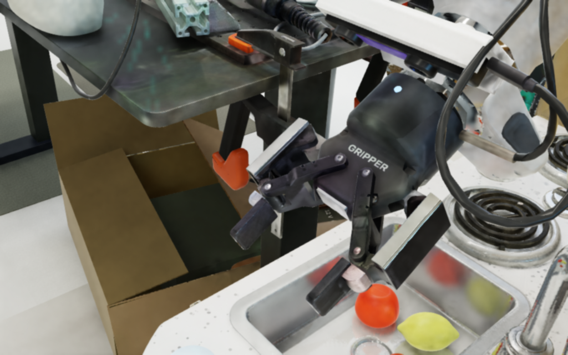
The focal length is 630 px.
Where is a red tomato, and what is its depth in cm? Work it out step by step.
Pixel: (375, 309)
Edge pixels: (359, 320), (396, 294)
Apparent size = √((396 - 359)² + (320 - 294)²) = 45 px
True size ≈ 4.7 cm
Depth = focal length × true size / apparent size = 630 × 4.7 / 45 = 65.8 cm
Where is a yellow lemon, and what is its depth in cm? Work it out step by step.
Pixel: (435, 334)
Edge pixels: (414, 314), (442, 349)
Apparent size = √((442 - 414)² + (349 - 314)²) = 45 px
True size ≈ 4.4 cm
Depth = focal length × true size / apparent size = 630 × 4.4 / 45 = 61.6 cm
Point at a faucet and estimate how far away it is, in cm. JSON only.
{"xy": [556, 276], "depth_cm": 42.7}
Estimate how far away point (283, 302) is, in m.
0.620
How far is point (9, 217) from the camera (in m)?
1.554
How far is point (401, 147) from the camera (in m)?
0.417
